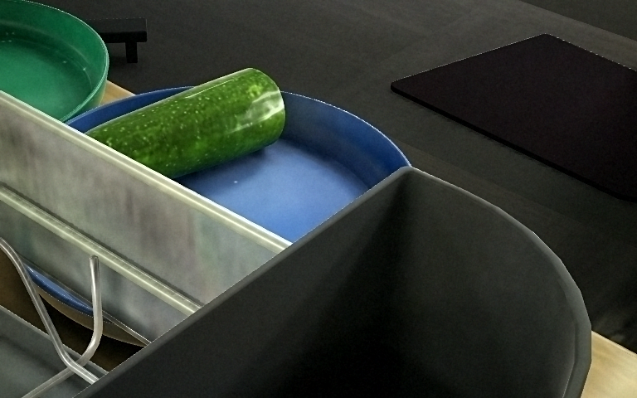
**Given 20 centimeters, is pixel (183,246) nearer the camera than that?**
No.

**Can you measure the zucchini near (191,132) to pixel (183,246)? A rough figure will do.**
Approximately 19 centimeters.

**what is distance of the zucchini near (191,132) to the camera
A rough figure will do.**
Approximately 47 centimeters.

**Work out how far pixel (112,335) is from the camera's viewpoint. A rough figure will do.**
Approximately 39 centimeters.

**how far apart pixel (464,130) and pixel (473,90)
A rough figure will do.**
Approximately 14 centimeters.

